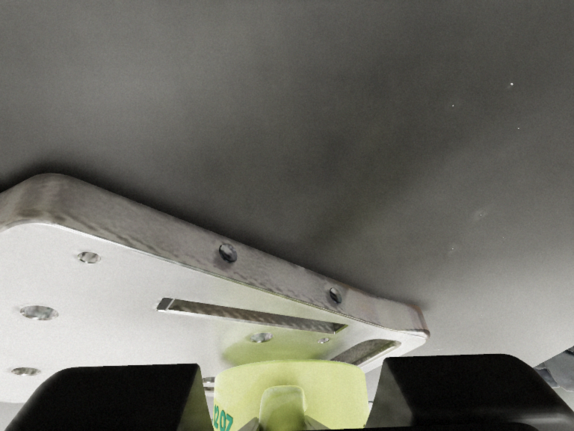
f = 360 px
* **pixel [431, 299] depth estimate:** 0.23 m
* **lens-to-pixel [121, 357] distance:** 0.19 m
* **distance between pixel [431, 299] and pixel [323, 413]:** 0.11 m
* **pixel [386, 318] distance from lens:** 0.21 m
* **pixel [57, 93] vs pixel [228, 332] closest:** Pixel [57, 93]
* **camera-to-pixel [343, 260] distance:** 0.18 m
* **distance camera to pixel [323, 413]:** 0.16 m
